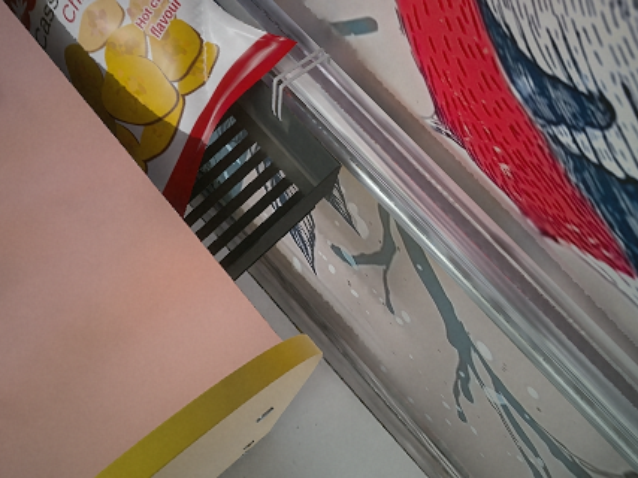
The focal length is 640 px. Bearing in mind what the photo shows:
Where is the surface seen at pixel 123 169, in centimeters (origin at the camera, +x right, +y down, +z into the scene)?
(-12.3, -4.4, 39.7)

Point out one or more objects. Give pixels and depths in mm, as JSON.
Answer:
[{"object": "black basket", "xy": [262, 105], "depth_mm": 452}]

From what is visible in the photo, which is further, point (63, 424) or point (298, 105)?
point (298, 105)

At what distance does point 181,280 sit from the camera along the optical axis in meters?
0.377

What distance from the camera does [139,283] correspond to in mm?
373

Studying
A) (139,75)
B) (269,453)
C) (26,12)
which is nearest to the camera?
(139,75)

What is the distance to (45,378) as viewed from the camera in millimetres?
346

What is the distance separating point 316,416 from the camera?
2.480 ft

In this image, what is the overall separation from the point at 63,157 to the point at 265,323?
0.538 feet

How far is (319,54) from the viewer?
43.3 centimetres

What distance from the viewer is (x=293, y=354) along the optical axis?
0.888ft

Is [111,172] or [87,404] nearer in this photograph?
[87,404]

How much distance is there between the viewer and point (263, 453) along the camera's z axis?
2.403 ft

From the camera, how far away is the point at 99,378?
13.78 inches

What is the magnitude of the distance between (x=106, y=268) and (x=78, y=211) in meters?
0.041

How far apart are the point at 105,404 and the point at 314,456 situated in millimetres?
440

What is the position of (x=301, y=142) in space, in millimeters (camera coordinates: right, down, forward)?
(-12, -66, 439)

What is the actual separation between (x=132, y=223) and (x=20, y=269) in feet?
0.225
